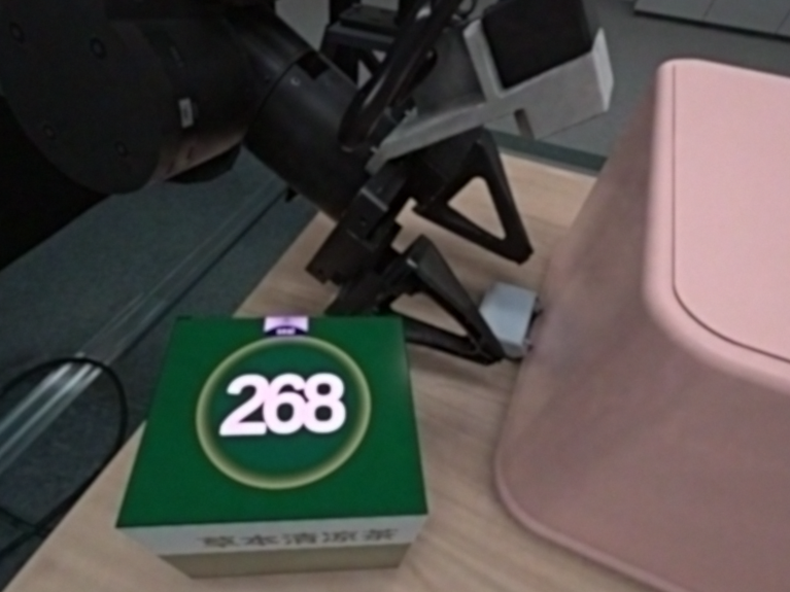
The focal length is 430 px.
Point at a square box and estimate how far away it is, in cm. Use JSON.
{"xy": [244, 414], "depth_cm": 13.4}
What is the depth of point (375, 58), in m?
1.489
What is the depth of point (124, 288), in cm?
106.8
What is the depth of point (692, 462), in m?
0.119
